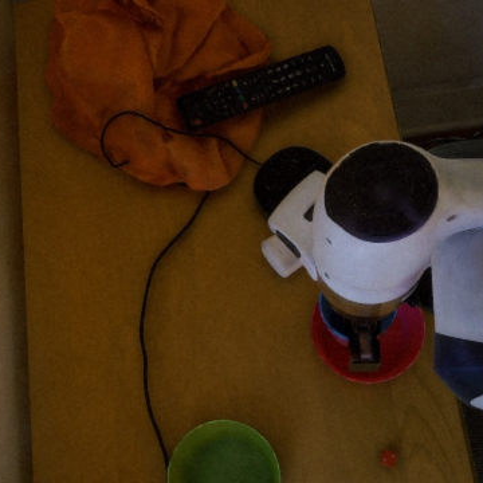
estimated depth of the black remote control (cm): 96.2
the black remote control real-world length (cm): 21.8
